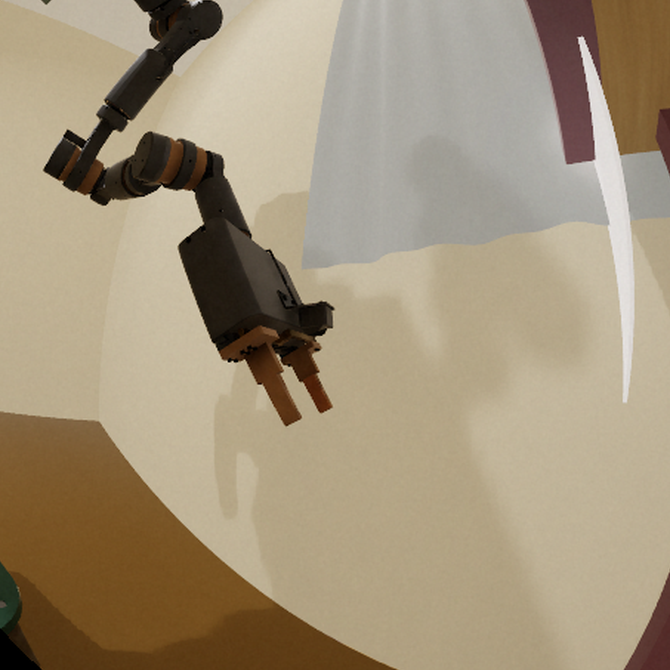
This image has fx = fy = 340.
How big is the depth gap between the spot at pixel [119, 181] and the spot at pixel [170, 182] (cm)?
5.3 cm.
How much distance lies between the spot at pixel [119, 181] and the spot at pixel [197, 15], point to point (cm)?
35.6 cm.
At what distance from the camera does the spot at pixel [240, 235] appear (cm)?
26.2 cm.
Camera distance of the spot at pixel [73, 187] (cm)?
40.7 cm.
I'm wondering how far the spot at pixel [96, 144] is from the spot at pixel [170, 182]. Use cm.
29.6 cm.
camera to the spot at pixel [197, 15] distance pls
Use cm.
36.4 cm.
how far away is the spot at pixel [117, 104] from the camera in this shot
Use cm.
37.8 cm.
